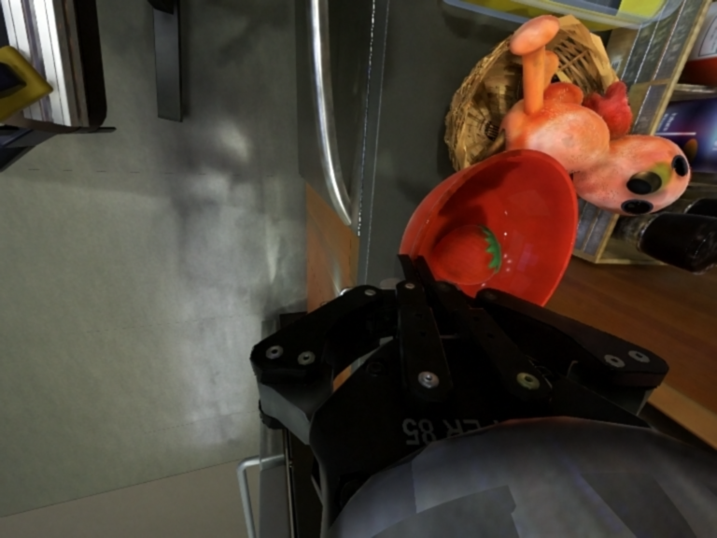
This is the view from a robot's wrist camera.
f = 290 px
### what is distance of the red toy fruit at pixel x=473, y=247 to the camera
It's about 0.187 metres away.

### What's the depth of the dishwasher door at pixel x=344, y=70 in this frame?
I'd estimate 0.403 metres.

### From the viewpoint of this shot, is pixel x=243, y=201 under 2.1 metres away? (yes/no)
yes

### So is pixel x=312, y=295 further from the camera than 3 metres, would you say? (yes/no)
no

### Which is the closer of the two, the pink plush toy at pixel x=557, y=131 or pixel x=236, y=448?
That's the pink plush toy at pixel x=557, y=131.

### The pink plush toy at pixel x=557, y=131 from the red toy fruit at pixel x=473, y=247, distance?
0.169 metres or so.

